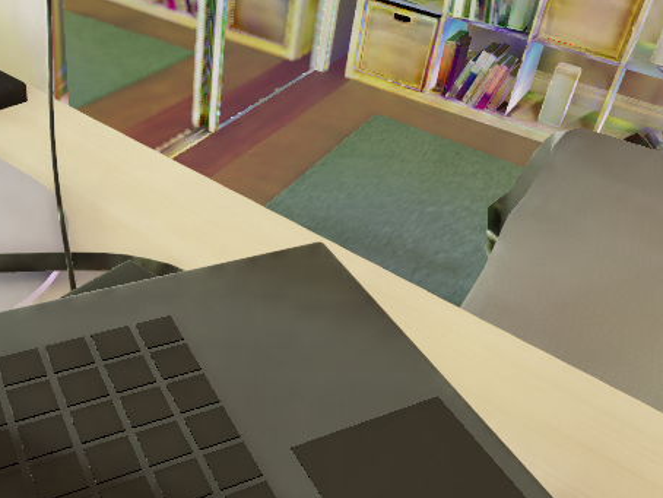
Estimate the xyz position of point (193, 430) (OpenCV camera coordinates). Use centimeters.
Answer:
(-5.1, 6.7, 27.7)

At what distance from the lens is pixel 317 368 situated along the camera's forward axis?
0.31 metres

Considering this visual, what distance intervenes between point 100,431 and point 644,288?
1.27m

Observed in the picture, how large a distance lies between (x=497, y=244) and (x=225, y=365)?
1206mm

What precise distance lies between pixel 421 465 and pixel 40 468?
135mm

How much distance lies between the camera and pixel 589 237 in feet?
4.85

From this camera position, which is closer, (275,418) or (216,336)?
(275,418)

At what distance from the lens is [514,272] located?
1.35 m

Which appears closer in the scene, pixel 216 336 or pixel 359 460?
pixel 359 460

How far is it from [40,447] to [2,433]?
16mm

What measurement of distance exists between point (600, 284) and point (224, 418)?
46.66 inches

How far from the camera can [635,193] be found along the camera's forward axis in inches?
65.30

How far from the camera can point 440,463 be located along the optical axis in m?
0.28

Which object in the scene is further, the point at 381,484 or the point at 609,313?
the point at 609,313

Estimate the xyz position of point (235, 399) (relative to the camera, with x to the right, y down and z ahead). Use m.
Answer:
(-0.037, 0.059, 0.293)

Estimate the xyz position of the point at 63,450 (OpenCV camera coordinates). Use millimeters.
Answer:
(-94, 71, 262)

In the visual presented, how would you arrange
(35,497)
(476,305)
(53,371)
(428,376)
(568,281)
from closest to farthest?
(35,497)
(53,371)
(428,376)
(476,305)
(568,281)

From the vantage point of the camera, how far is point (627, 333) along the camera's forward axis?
4.117 ft

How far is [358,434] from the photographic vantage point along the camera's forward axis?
28.8cm

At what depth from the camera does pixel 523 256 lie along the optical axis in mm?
1395

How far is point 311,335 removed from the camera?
1.083 ft

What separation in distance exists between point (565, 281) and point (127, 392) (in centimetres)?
116.6

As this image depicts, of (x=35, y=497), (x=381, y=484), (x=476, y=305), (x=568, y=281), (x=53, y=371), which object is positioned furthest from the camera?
(x=568, y=281)
